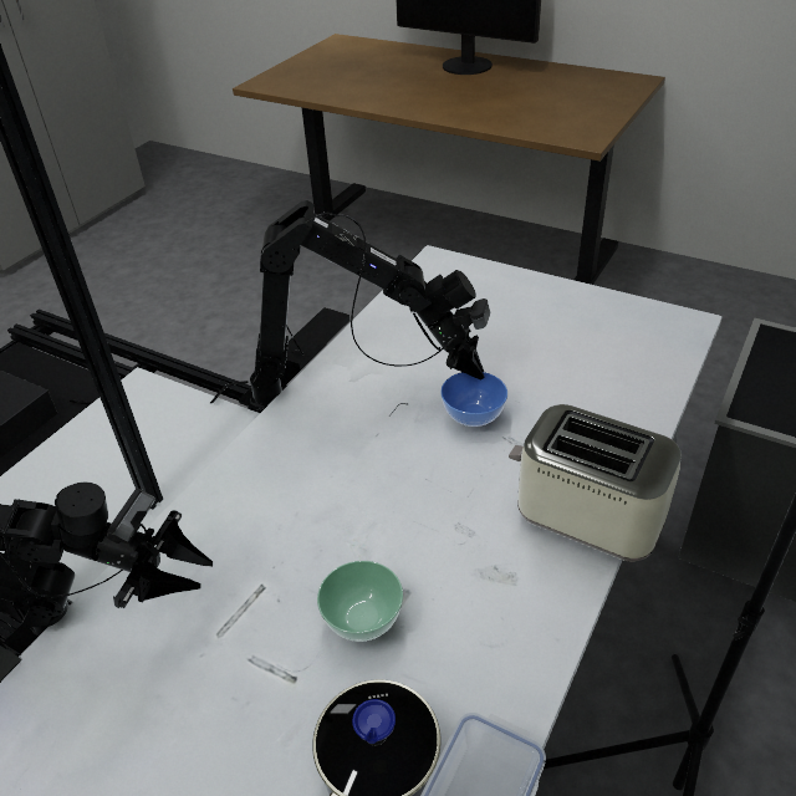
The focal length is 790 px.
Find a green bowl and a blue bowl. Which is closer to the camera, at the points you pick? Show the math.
Green bowl: at (371, 608), depth ≈ 123.1 cm
Blue bowl: at (462, 393), depth ≈ 158.8 cm
Comparison: 123.1 < 158.8
Closer: green bowl
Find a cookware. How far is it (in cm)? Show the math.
Pixel: (371, 730)
Edge pixels: (313, 737), (441, 737)
Span in pixels = 441 - 313 = 128 px
Physical span ≈ 16.3 cm
Distance from the camera = focal length × physical span / span in pixels = 790 × 16.3 / 128 = 100.6 cm
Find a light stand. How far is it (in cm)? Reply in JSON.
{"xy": [731, 661], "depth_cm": 121.4}
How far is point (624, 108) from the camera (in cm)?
276.9
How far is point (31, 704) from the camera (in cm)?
114.3
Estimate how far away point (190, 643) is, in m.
1.207
